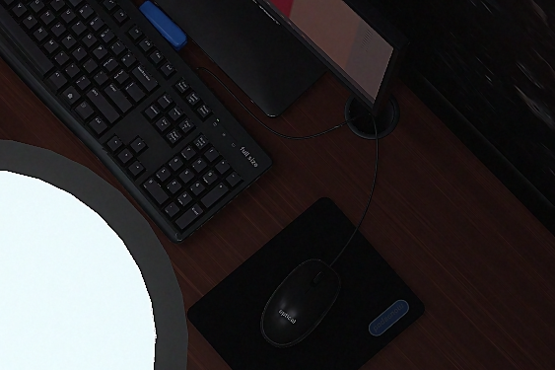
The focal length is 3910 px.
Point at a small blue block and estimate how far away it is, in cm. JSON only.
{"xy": [180, 37], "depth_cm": 450.3}
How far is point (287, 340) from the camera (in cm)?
443.7
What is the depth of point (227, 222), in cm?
448.7
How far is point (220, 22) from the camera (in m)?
4.519
